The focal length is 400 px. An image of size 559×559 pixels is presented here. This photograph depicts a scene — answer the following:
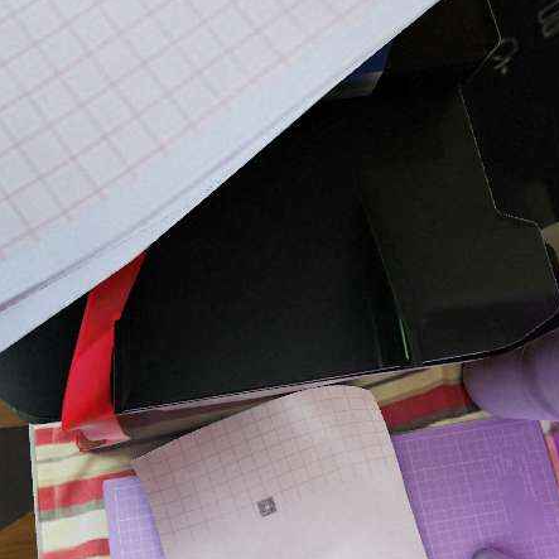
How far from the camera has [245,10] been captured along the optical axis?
0.540ft

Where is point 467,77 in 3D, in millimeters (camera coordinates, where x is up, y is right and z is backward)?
(114, 104, -284)

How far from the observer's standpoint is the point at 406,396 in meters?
0.439

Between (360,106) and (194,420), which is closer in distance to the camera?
(360,106)

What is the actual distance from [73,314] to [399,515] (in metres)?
0.364

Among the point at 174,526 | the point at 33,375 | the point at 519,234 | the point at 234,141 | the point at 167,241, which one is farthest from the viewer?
the point at 174,526

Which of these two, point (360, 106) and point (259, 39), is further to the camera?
point (360, 106)

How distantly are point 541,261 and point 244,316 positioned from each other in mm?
169

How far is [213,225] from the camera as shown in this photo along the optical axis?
0.757ft

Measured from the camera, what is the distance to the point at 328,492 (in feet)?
1.263

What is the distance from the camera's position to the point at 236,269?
0.225m

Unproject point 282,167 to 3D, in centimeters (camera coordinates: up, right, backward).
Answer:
(6.2, -0.2, -25.0)

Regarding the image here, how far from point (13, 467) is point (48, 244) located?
586 mm

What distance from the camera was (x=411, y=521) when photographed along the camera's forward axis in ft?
1.280

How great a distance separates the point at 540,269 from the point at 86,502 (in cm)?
40.2

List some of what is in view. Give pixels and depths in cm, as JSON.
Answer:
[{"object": "red ribbon", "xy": [83, 394], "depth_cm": 17.4}]

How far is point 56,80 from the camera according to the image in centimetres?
14.1

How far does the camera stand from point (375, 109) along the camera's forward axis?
272mm
